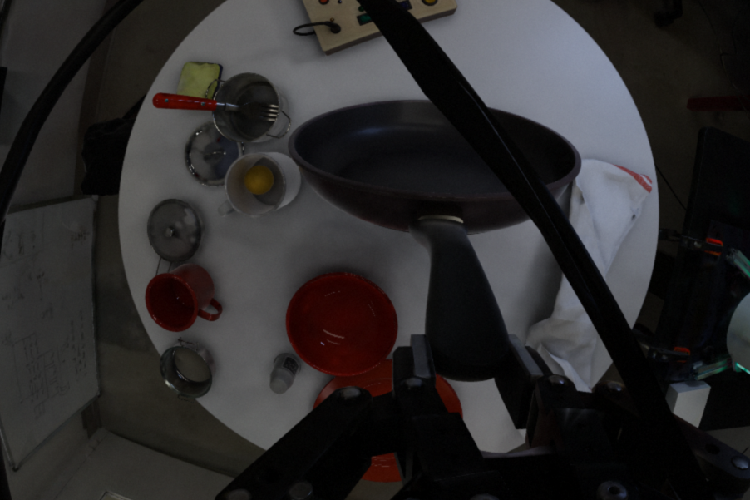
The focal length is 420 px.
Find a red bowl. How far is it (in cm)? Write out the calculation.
Location: (347, 328)
Opposite edges: (286, 324), (398, 324)
Apparent size = 398 − 286 = 112 px
Actual size ≈ 16.2 cm
Depth = focal length × actual size / apparent size = 420 × 16.2 / 112 = 60.8 cm
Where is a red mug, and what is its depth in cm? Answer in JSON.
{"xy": [167, 290], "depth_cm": 62.2}
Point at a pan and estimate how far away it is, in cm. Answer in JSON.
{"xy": [359, 150], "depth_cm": 52.9}
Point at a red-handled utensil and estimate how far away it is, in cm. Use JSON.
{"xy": [254, 114], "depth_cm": 53.3}
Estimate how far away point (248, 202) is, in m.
0.553
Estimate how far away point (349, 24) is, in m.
0.490
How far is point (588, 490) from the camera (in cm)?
6.8
